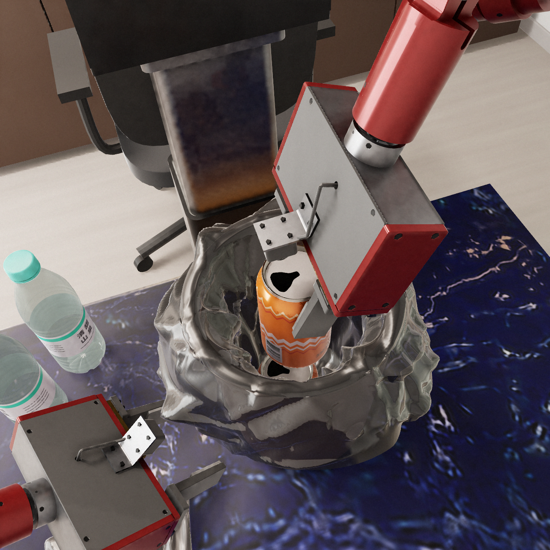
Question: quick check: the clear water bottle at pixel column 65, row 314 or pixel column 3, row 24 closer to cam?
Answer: The clear water bottle at pixel column 65, row 314.

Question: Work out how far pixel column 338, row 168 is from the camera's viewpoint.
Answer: Approximately 36.2 centimeters.

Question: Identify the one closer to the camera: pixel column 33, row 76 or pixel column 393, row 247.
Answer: Pixel column 393, row 247.

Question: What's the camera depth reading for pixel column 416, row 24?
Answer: Approximately 29.1 centimeters.

